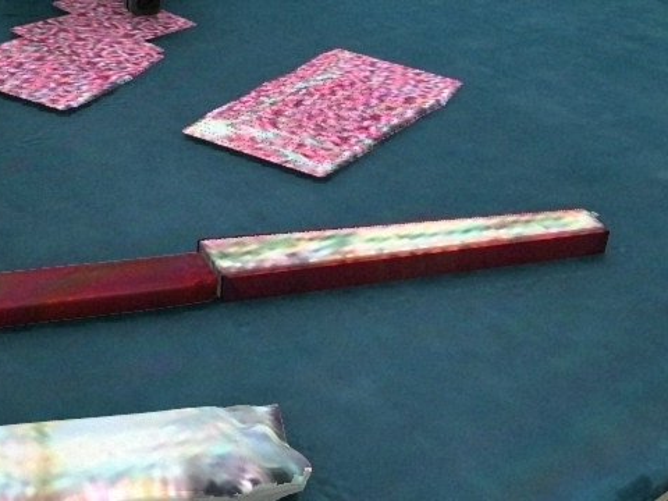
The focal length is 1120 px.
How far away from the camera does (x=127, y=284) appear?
1.567ft

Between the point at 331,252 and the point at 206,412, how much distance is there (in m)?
0.134

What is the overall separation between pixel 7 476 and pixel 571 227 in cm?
30.2

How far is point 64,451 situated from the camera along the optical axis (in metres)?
0.370

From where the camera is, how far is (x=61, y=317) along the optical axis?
46.9 cm

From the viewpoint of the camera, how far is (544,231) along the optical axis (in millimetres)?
543

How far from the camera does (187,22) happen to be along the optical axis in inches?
30.51

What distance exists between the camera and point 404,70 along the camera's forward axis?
73.8 cm

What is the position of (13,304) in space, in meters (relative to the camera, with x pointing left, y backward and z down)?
(0.131, -0.460, 0.022)

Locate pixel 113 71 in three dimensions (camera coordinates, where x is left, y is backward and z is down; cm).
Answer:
(13.5, -69.2, -11.0)

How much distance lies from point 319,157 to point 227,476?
0.279 meters

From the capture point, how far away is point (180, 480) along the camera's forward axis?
0.364 m

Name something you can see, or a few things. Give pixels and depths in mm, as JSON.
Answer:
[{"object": "pink strip", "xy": [67, 80], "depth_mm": 673}, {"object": "long dark red bar", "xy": [461, 237], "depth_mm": 531}, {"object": "pink speckled rectangle", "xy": [404, 98], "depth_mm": 693}, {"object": "pink speckled card", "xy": [159, 22], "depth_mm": 768}]

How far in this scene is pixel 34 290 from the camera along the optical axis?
18.49 inches

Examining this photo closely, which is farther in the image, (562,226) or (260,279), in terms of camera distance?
(562,226)

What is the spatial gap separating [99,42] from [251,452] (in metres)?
0.421

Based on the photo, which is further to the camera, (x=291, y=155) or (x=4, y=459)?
(x=291, y=155)

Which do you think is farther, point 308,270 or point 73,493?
point 308,270
